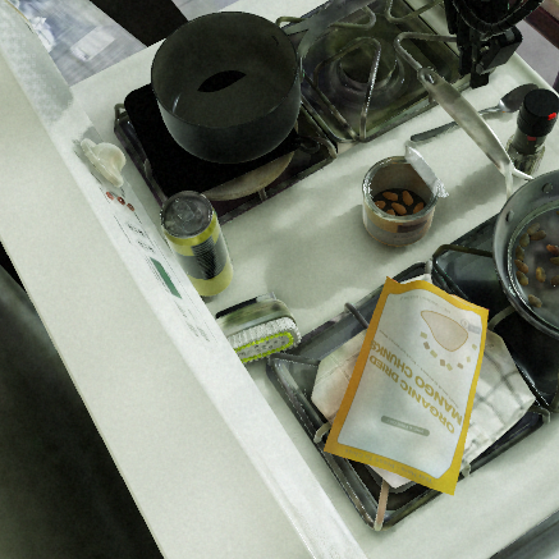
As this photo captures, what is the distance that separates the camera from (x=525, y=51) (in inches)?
82.80

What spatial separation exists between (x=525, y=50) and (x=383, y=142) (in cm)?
137.8

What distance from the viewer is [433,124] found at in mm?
944

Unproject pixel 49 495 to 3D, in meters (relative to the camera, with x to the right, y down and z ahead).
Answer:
(-0.261, 0.245, 0.859)

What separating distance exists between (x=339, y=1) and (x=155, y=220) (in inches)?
13.08

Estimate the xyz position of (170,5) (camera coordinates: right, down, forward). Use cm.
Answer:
(-18.5, -46.6, 128.4)

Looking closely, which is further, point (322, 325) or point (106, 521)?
point (106, 521)

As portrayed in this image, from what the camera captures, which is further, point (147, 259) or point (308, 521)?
point (147, 259)

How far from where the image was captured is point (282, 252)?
34.87 inches

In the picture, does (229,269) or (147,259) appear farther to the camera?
(229,269)

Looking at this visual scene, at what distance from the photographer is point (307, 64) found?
1.023m

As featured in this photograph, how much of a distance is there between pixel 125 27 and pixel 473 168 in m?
0.676

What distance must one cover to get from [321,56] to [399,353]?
491mm

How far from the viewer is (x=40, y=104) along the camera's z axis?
0.673 metres

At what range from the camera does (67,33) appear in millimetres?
1264

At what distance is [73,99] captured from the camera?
0.808 m

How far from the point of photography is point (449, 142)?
3.054ft
